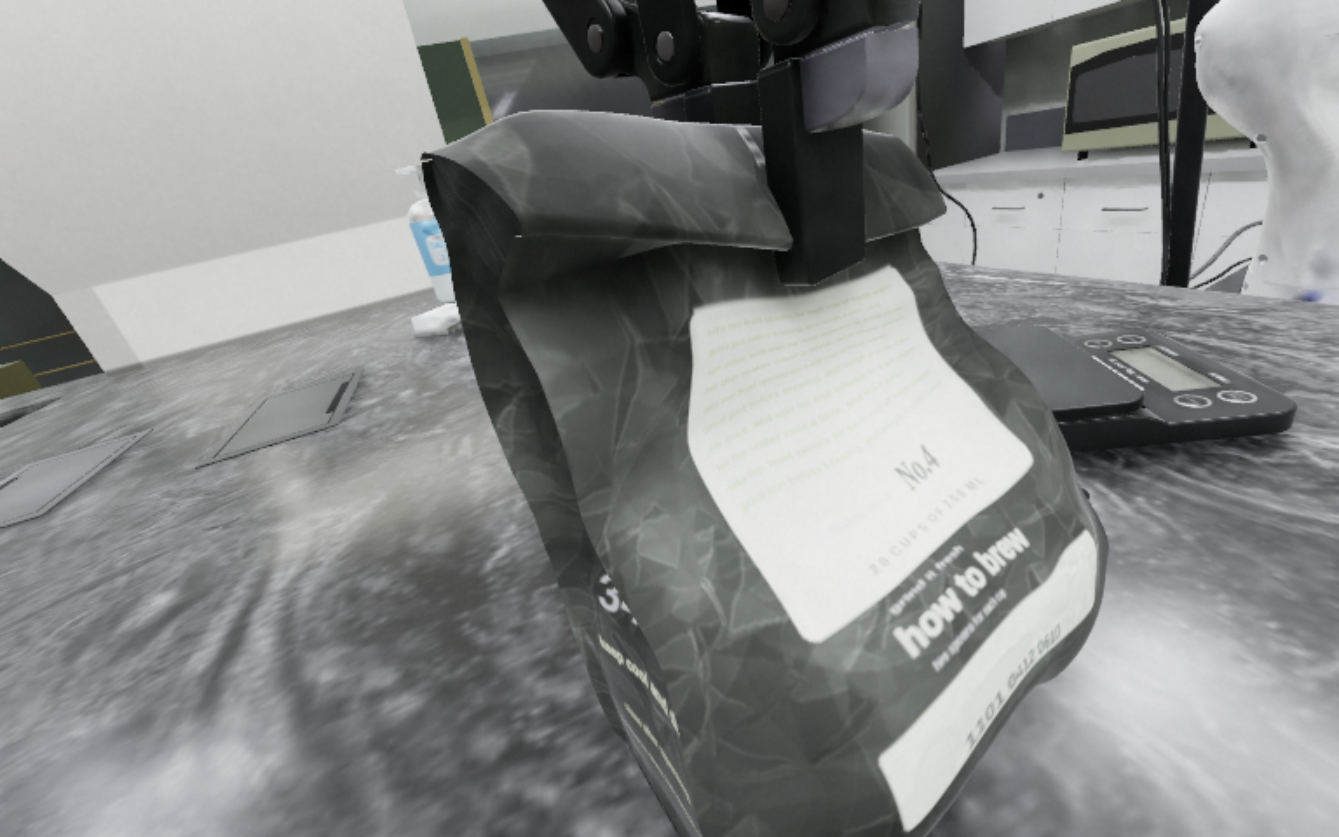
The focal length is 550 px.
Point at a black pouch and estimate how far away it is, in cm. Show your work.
Pixel: (724, 550)
Endpoints: (660, 118), (933, 828)
Size in pixels = √((933 - 660)² + (828 - 118)²) = 761 px
Actual size ≈ 13.8 cm
Depth = focal length · actual size / size in pixels = 550 · 13.8 / 761 = 10.0 cm
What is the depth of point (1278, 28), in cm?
43.8
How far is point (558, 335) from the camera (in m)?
0.08
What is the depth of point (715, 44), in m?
0.10
